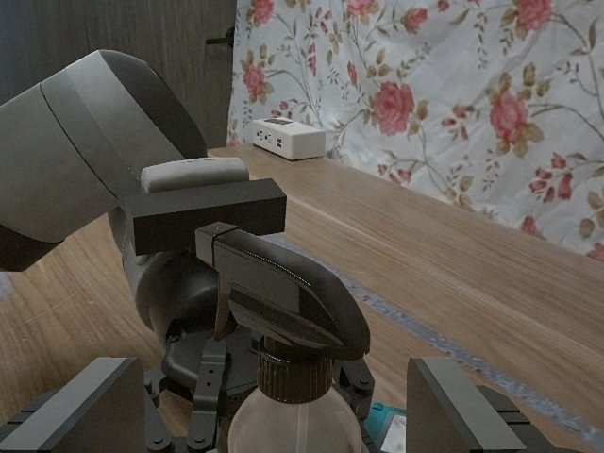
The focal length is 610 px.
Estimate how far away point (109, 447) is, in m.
0.088
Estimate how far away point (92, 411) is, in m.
0.081
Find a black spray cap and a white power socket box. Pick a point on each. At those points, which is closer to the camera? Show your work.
Black spray cap: pixel (313, 312), depth ≈ 22.8 cm
White power socket box: pixel (273, 139), depth ≈ 106.6 cm
Depths: 22.8 < 106.6
Closer: black spray cap
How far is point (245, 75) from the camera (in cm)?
121.3
